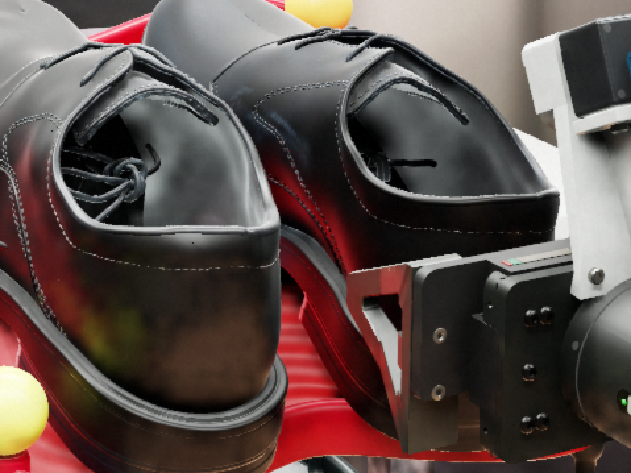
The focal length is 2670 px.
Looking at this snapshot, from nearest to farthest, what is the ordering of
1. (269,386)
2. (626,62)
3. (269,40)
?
(626,62) < (269,386) < (269,40)

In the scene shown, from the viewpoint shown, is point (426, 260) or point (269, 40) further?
point (269, 40)

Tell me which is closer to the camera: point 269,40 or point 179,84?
point 179,84

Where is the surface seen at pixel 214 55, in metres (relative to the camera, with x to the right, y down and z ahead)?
(-0.041, -0.073, 1.086)

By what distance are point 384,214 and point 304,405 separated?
0.080 m

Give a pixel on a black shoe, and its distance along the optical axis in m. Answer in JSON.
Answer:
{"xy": [61, 144], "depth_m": 0.943}

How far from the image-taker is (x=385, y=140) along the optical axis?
1.126 m

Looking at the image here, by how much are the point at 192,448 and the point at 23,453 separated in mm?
61

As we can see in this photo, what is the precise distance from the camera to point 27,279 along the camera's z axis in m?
0.974

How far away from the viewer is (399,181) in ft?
3.647

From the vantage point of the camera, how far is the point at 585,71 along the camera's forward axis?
2.881 ft

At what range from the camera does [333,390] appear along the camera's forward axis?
3.332ft

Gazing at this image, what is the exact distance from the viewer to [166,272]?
899 millimetres

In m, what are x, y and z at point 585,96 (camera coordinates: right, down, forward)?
(0.089, -0.046, 0.880)

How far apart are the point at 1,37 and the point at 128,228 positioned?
19.1 cm

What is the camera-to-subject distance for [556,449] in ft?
2.956

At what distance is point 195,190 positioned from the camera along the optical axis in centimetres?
101.7

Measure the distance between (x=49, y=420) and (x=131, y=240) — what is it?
0.089 meters
